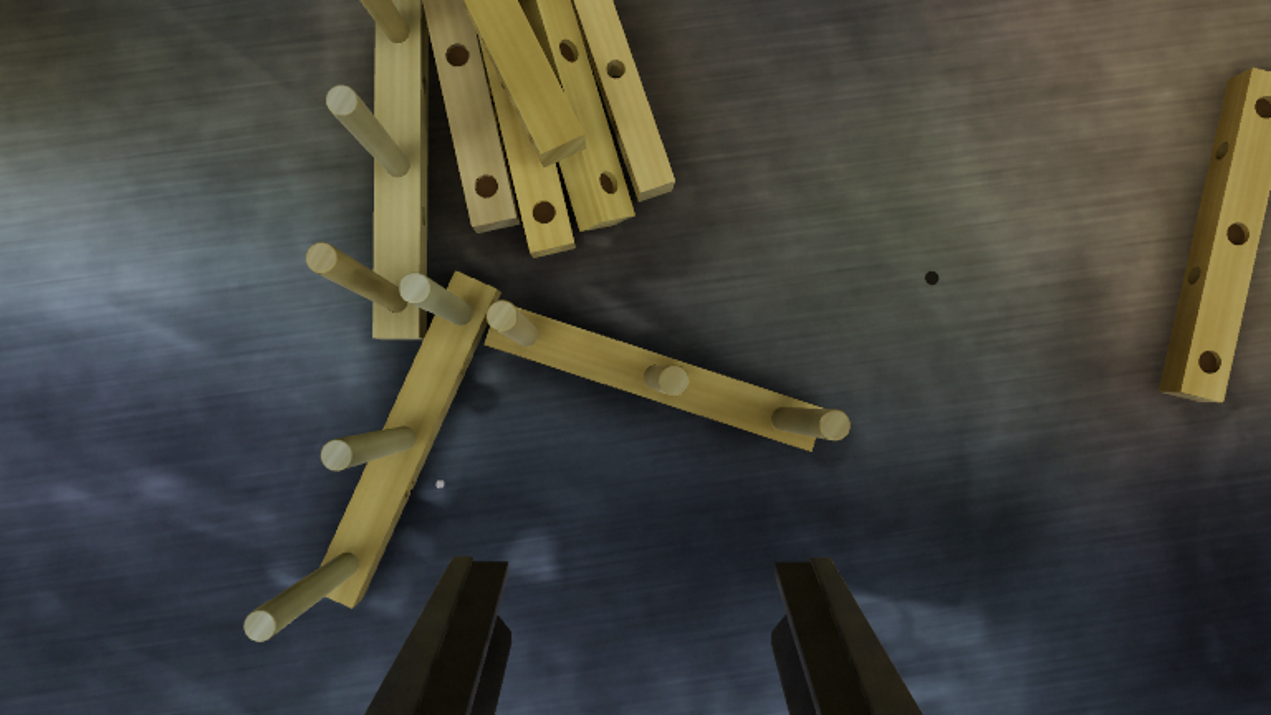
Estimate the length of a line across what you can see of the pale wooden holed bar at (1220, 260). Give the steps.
Actual size ≈ 13.7 cm
Opposite edges: (1190, 400), (1263, 69)
Apparent size = √((1263 - 1190)² + (400 - 69)²) = 339 px
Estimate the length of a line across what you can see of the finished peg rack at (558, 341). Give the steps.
Actual size ≈ 11.1 cm
Opposite edges: (486, 319), (843, 437)
Apparent size = √((843 - 486)² + (437 - 319)²) = 376 px
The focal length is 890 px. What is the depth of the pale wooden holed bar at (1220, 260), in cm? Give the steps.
Distance from the camera = focal length × actual size / apparent size = 890 × 13.7 / 339 = 36.0 cm
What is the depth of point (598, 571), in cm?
36.2
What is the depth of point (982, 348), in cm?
37.0
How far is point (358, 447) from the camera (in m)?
0.268
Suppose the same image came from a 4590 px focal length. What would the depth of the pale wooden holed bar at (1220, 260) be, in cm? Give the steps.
Distance from the camera = focal length × actual size / apparent size = 4590 × 13.7 / 339 = 185.5 cm
